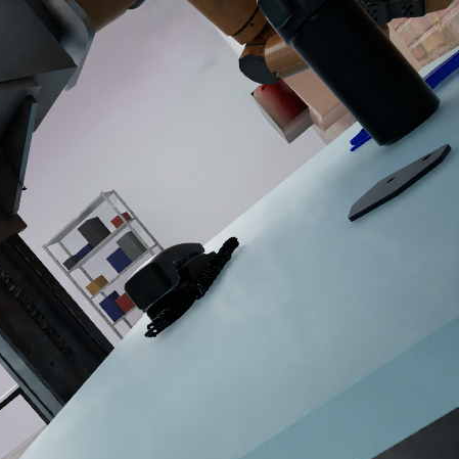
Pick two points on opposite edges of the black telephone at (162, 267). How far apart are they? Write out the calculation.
Physical span ≈ 4.2 cm
Endpoints: (153, 255), (176, 286)
Span in pixels = √((176 - 153)² + (286 - 255)²) = 39 px
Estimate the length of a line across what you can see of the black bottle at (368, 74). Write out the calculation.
Physical span ≈ 14.7 cm
Endpoints: (315, 13), (416, 128)
Span in pixels = √((416 - 315)² + (128 - 13)²) = 153 px
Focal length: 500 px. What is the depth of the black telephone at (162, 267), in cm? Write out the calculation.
Depth = focal length × physical span / span in pixels = 500 × 4.2 / 39 = 53.8 cm
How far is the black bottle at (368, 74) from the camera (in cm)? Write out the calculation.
Depth = focal length × physical span / span in pixels = 500 × 14.7 / 153 = 48.0 cm
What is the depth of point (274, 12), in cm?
47.9
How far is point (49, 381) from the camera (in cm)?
74.4
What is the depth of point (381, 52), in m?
0.473
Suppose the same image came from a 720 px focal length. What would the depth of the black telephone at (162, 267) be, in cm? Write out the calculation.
Depth = focal length × physical span / span in pixels = 720 × 4.2 / 39 = 77.5 cm
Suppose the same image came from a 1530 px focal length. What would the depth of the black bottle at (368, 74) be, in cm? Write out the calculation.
Depth = focal length × physical span / span in pixels = 1530 × 14.7 / 153 = 147.0 cm
